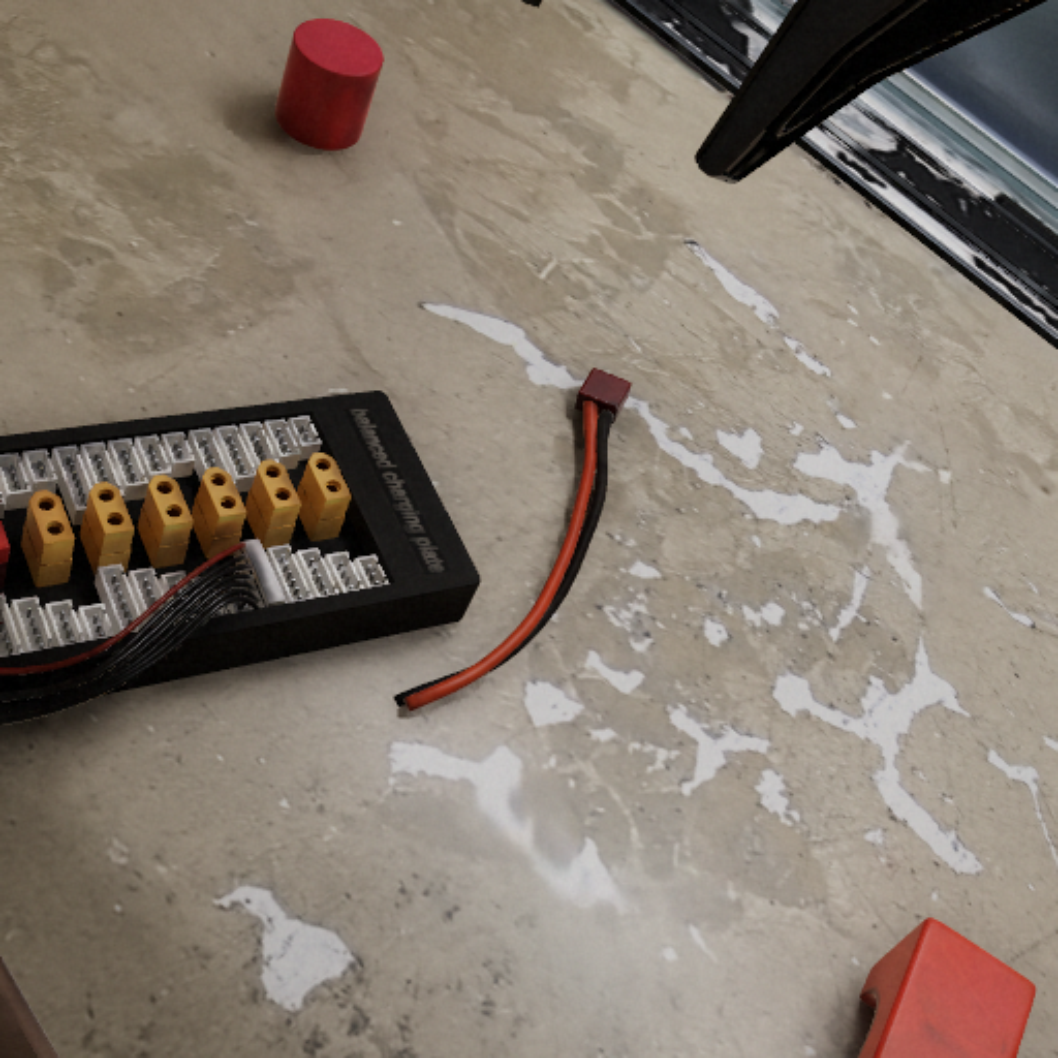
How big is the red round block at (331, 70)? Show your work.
Real span ≈ 4.0 cm
Edge pixels: (313, 146), (344, 23)
Span in the image = √((344 − 313)² + (146 − 23)²) = 127 px
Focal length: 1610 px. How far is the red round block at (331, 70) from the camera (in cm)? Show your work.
Depth = focal length × real span / span in the image = 1610 × 4.0 / 127 = 50.7 cm
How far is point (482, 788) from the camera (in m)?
0.390
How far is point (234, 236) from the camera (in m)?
0.485
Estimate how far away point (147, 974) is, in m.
0.334
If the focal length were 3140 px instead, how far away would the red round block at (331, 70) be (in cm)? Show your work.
Depth = focal length × real span / span in the image = 3140 × 4.0 / 127 = 98.9 cm
